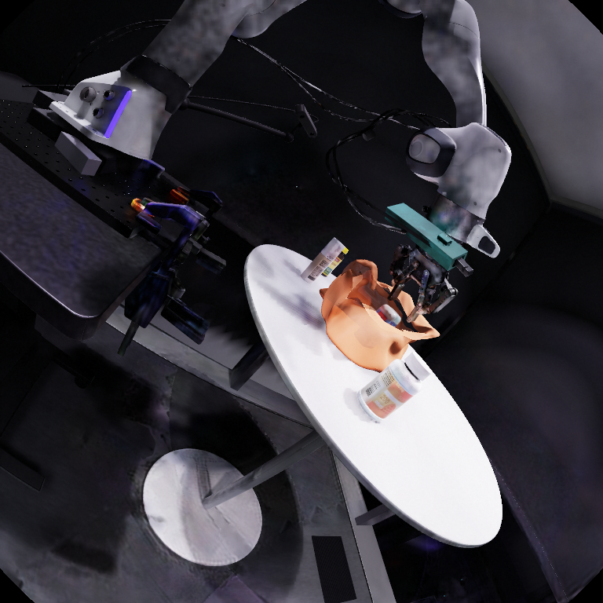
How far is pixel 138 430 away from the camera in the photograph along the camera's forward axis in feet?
3.382

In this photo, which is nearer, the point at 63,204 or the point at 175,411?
the point at 63,204

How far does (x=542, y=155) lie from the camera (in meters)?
1.172

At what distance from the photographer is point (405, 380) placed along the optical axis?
1.037 feet

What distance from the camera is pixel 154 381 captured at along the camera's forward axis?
132.8 centimetres

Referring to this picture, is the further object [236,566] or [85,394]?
[85,394]

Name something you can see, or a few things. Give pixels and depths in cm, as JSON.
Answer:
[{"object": "white cylinder container", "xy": [310, 272], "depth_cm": 62.6}, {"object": "orange bag", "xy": [345, 296], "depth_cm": 48.4}, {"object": "pill bottle", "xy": [391, 385], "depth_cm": 32.5}]

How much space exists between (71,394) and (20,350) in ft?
1.154

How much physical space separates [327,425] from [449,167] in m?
0.381

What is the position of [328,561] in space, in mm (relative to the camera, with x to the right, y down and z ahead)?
(146, 1400, 1022)

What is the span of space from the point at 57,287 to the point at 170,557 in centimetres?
114.4

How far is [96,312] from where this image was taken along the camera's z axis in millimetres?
164

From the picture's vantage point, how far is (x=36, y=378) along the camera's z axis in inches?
26.76

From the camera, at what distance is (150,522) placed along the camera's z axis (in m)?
0.715

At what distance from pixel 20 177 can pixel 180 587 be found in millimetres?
1257

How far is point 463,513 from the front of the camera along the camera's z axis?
0.923 feet

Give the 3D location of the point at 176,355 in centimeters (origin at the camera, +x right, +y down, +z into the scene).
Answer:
(-78.5, 33.7, 159.7)

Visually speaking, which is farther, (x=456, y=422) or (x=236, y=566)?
(x=236, y=566)
